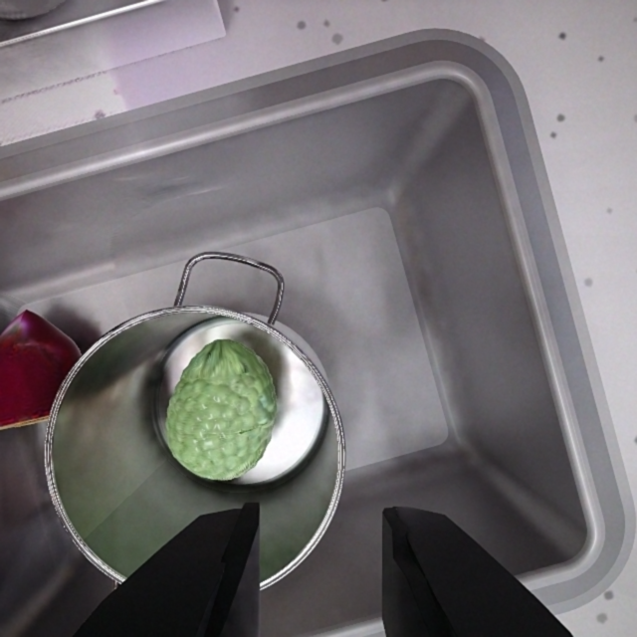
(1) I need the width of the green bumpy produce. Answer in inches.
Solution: 1.6 inches
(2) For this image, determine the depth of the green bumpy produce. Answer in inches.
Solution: 5.3 inches
